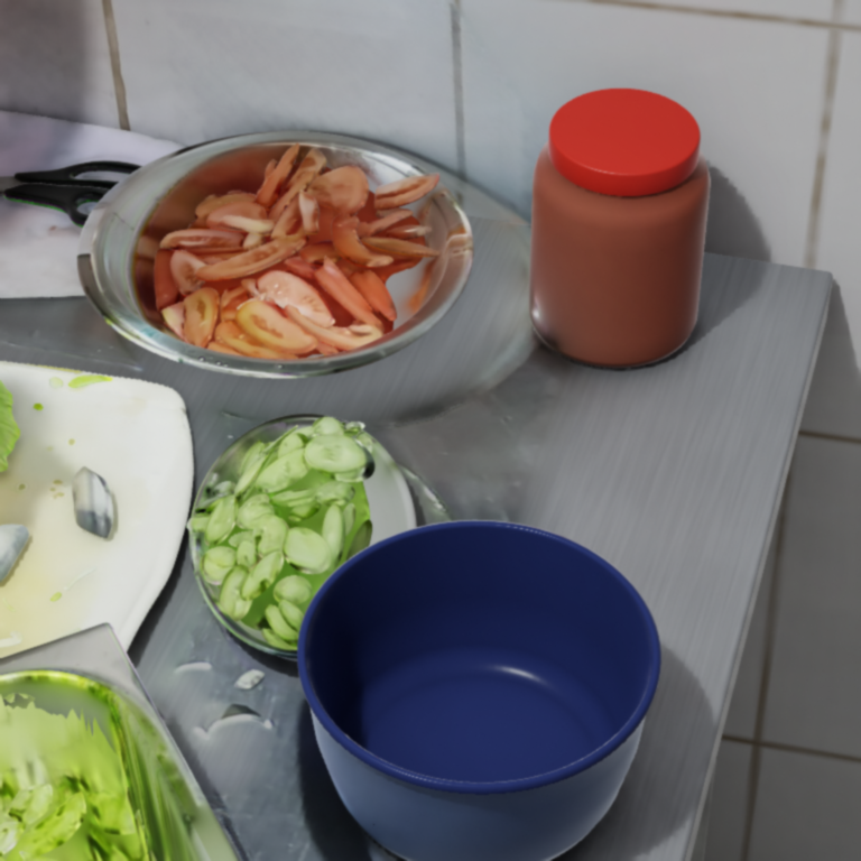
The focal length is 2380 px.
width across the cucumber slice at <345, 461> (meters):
0.04
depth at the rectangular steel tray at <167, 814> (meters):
1.20
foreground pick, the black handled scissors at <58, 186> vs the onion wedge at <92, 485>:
onion wedge
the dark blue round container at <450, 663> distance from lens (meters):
1.37
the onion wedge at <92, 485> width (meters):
0.02
